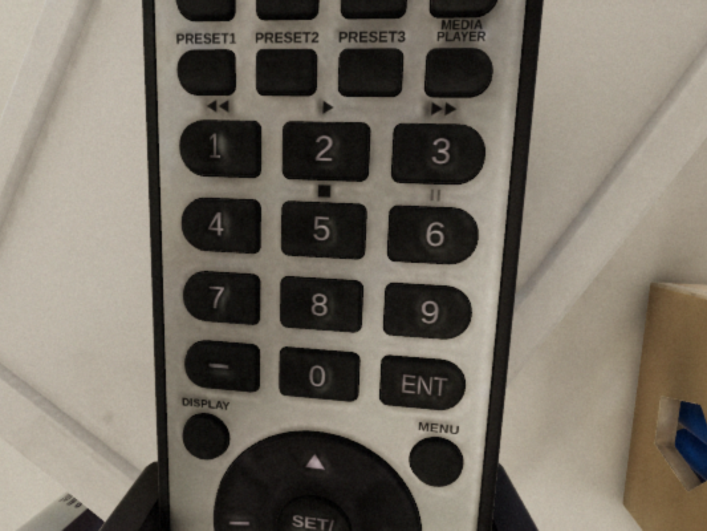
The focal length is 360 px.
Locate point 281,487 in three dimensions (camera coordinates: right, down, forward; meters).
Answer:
(-0.010, 0.032, 0.052)

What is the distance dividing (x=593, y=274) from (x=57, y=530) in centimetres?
28.2

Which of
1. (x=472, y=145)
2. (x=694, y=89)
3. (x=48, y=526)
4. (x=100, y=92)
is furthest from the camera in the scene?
(x=48, y=526)

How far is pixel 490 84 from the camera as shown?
1.69 inches

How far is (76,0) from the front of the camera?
11.8 cm

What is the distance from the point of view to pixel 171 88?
0.05 m

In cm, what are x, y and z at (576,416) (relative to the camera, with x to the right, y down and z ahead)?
(13.8, 9.3, 22.6)

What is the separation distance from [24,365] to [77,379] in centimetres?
2.5

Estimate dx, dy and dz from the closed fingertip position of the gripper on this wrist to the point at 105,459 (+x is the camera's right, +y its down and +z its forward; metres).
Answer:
(-0.089, 0.029, 0.066)

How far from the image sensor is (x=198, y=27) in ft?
0.15

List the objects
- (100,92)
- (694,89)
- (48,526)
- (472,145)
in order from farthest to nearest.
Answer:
(48,526), (100,92), (694,89), (472,145)

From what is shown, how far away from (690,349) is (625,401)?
2.31 inches

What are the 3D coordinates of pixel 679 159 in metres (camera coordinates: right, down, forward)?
(0.085, -0.027, 0.095)

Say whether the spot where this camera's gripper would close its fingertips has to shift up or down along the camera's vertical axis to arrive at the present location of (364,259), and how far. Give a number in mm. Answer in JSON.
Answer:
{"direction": "up", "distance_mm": 46}

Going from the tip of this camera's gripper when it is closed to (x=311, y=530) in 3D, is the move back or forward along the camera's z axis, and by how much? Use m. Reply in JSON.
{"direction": "back", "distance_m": 0.020}

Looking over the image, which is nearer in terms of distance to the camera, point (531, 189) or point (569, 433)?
point (531, 189)

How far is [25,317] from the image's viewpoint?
0.462ft

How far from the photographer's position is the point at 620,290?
0.21 metres

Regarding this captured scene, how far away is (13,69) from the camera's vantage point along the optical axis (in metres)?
0.26

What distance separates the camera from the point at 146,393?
0.14m

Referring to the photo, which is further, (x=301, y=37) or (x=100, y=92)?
(x=100, y=92)

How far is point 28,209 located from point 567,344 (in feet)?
0.91

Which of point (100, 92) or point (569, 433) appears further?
point (569, 433)

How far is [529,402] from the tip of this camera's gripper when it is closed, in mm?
201

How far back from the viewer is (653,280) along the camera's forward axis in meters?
0.21

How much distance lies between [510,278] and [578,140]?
8.1cm

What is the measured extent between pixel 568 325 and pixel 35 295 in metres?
0.27
